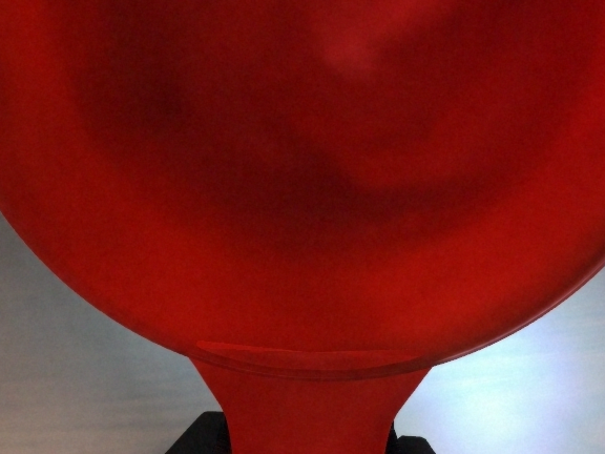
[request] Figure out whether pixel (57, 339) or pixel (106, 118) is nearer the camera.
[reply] Pixel (106, 118).
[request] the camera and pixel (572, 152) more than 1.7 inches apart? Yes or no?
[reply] Yes.
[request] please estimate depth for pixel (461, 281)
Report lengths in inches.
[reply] 3.0 inches.
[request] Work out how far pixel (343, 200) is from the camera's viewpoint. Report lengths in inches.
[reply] 3.5 inches.
